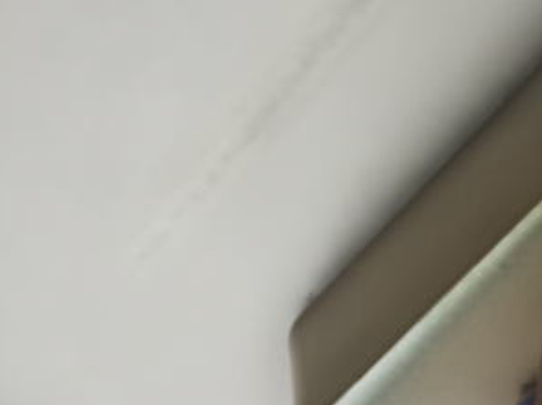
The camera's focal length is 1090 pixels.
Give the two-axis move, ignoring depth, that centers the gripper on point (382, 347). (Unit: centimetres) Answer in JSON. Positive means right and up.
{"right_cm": 2.6, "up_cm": -1.3}
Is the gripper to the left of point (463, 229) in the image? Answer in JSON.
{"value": true}
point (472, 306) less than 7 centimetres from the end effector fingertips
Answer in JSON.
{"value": true}
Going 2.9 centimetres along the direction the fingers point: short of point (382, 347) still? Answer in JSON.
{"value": false}
